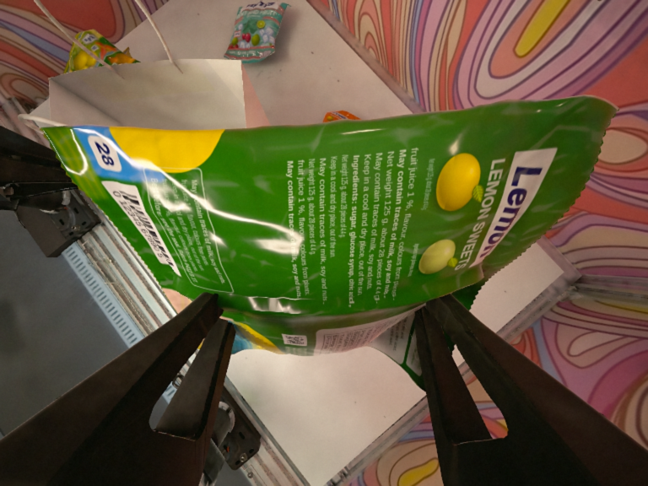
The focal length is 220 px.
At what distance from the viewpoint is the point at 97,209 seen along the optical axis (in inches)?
20.13

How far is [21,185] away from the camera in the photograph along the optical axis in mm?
202

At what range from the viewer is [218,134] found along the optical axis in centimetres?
6.1

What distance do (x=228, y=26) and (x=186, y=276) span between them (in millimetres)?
727

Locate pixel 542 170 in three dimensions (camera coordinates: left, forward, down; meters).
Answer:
(-0.063, 0.062, -0.021)

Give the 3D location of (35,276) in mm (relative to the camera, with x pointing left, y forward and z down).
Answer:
(676, 506, 78)

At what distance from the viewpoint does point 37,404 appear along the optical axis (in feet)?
1.586

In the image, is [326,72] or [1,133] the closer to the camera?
[1,133]

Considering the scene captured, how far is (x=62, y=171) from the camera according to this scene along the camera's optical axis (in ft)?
0.647

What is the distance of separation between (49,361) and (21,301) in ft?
0.510

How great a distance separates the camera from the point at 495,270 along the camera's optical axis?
0.304ft

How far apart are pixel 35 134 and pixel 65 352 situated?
537 millimetres

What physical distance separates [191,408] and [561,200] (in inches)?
5.70

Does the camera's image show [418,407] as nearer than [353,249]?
No

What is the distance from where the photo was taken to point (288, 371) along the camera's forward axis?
465mm

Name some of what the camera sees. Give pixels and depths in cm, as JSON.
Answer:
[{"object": "paper bag", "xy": [176, 81], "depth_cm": 25.6}, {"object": "green snack bag", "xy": [382, 237], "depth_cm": 6.3}, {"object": "teal snack bag", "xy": [254, 27], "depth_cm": 48.1}]

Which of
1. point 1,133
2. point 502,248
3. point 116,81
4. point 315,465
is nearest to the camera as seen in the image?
point 502,248

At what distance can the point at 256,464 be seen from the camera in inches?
18.00
